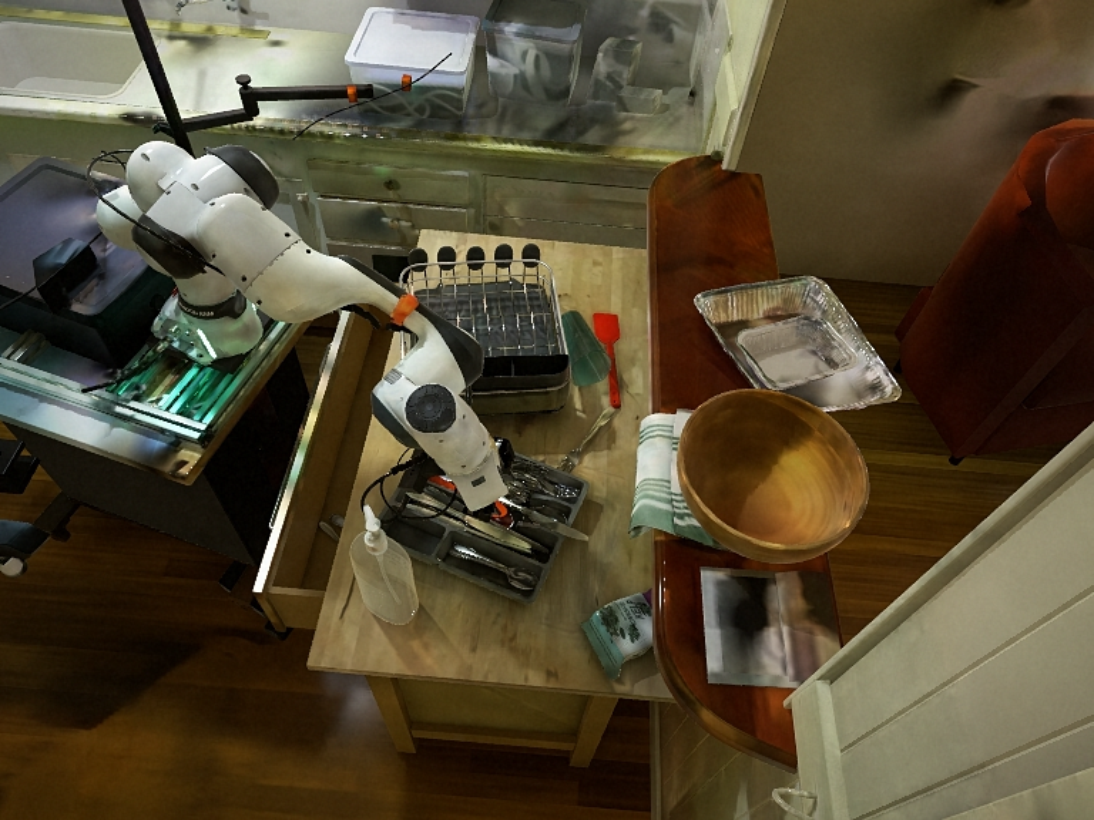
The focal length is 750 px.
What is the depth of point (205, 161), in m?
1.057
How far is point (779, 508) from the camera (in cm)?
119.3
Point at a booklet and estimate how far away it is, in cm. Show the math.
Position in the image: (792, 608)
Edges: (703, 626), (837, 631)
Apparent size = √((837 - 703)² + (631 - 626)²) = 134 px
Real size ≈ 19.0 cm
Depth = focal length × real size / apparent size = 750 × 19.0 / 134 = 106.3 cm
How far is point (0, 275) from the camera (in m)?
1.478
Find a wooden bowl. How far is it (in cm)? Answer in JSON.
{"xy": [767, 470], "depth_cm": 122.7}
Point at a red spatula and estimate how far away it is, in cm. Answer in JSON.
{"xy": [606, 333], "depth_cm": 163.8}
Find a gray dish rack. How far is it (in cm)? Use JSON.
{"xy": [499, 306], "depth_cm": 160.8}
